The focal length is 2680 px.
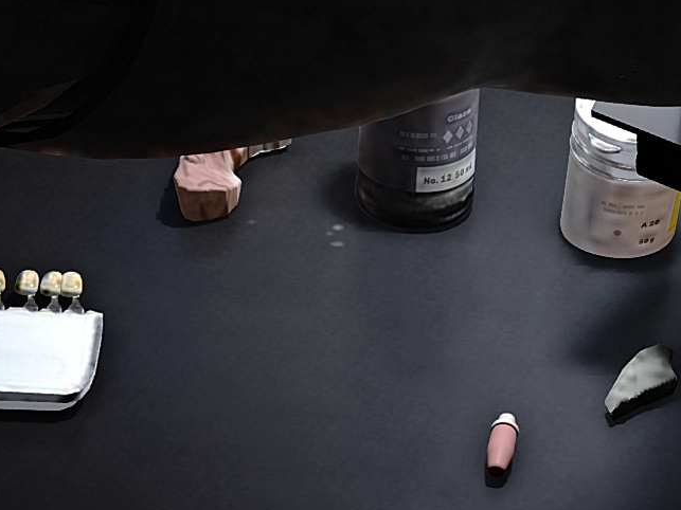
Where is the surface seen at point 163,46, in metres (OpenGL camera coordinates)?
(-0.035, 0.041, -0.526)

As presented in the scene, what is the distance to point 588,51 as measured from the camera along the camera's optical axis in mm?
650

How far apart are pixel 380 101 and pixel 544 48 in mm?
60

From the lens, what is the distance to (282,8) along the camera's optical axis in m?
0.541

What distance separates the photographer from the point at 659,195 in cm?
97.8

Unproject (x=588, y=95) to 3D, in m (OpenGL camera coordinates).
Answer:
(0.061, 0.040, -0.663)

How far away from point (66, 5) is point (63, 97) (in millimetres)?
86

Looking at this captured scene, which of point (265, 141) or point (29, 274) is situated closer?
point (265, 141)

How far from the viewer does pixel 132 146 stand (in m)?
0.556

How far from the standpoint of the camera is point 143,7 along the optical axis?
64.6 cm

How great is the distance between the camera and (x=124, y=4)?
1.705 ft

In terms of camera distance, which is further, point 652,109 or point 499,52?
point 652,109

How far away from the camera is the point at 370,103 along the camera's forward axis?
595mm

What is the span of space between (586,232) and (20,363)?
220mm

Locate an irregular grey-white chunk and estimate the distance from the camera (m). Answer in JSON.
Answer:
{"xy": [643, 380], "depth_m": 0.922}

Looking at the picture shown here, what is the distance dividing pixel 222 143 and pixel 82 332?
369mm

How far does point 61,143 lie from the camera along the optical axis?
0.546 meters

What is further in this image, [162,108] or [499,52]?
[499,52]
